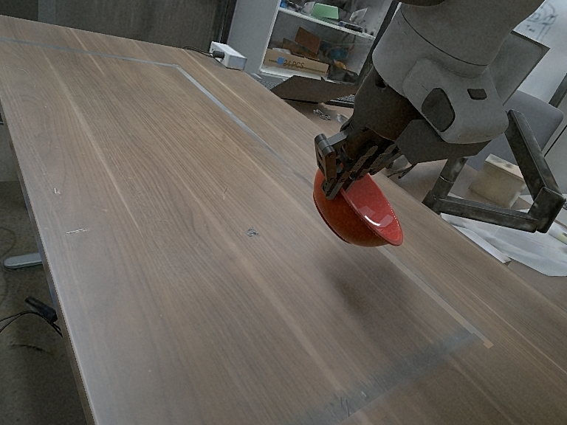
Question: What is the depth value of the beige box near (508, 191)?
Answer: 121.7 cm

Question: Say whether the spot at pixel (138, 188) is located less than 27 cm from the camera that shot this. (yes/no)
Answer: no

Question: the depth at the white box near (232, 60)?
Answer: 132.9 cm

